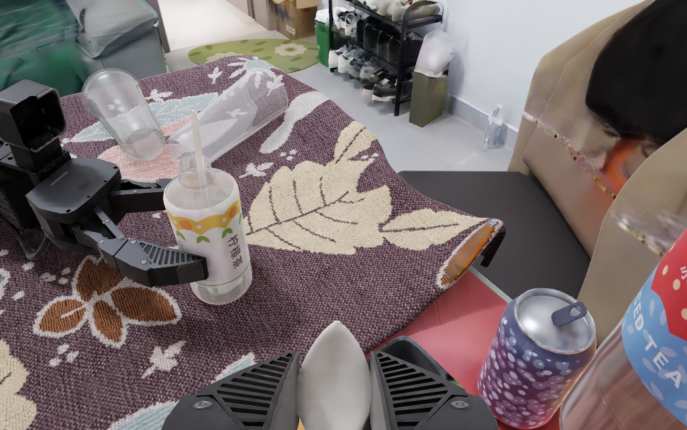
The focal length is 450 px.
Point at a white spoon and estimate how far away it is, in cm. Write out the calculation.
Pixel: (335, 385)
Edges: (298, 375), (371, 375)
Apparent size = 371 - 298 = 73 px
True size ≈ 2.7 cm
Distance from the camera = focal length × true size / apparent size = 450 × 2.7 / 73 = 16.6 cm
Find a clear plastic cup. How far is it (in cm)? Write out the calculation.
Pixel: (225, 112)
Edges: (223, 92), (252, 134)
Apparent size = √((252 - 223)² + (134 - 92)²) = 51 px
True size ≈ 7.2 cm
Distance from the camera = focal length × true size / apparent size = 450 × 7.2 / 51 = 63.5 cm
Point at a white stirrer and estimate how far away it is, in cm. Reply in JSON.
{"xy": [198, 148], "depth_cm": 37.0}
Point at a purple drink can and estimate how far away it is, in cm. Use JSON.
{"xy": [561, 340], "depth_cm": 30.4}
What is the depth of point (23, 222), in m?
0.488
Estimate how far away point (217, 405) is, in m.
0.124
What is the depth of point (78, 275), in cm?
48.6
